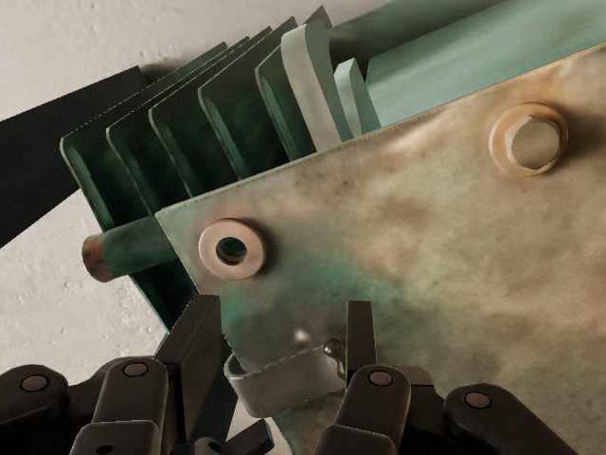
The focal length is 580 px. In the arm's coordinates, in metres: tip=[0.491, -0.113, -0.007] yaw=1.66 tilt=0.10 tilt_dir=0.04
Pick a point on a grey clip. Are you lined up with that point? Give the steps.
Grey clip: at (306, 372)
Where the gripper would land: (299, 259)
Gap right in the image ~ 0.003 m
Gap up in the image ~ -0.046 m
Image right, in the arm's axes = (cos(yaw), sin(yaw)) = (cos(1.66), sin(1.66)) = (-0.089, 0.996)
Image up, in the arm's axes = (-sin(yaw), cos(yaw)) = (-0.996, -0.089)
Move = gap right * image right + gap up * image up = 0.003 * (-0.089, 0.996) + (-0.046) * (-0.996, -0.089) = (0.046, 0.007) m
Target = tip + move = (0.491, -0.113) + (0.046, 0.007) = (0.537, -0.106) m
Length of the move = sqrt(0.046**2 + 0.007**2) = 0.047 m
Lined up (within 0.02 m)? 0.047 >= 0.02, so no
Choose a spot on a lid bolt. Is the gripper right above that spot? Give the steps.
Lid bolt: at (522, 147)
Where the gripper would land: (299, 259)
Gap right in the image ~ 0.068 m
Gap up in the image ~ 0.045 m
Image right, in the arm's axes = (cos(yaw), sin(yaw)) = (cos(1.66), sin(1.66)) = (-0.089, 0.996)
Image up, in the arm's axes = (-sin(yaw), cos(yaw)) = (-0.996, -0.089)
Move = gap right * image right + gap up * image up = 0.068 * (-0.089, 0.996) + 0.045 * (-0.996, -0.089) = (-0.051, 0.064) m
Target = tip + move = (0.491, -0.113) + (-0.051, 0.064) = (0.440, -0.049) m
Length of the move = sqrt((-0.051)**2 + 0.064**2) = 0.082 m
Lined up (within 0.02 m)? 0.082 >= 0.02, so no
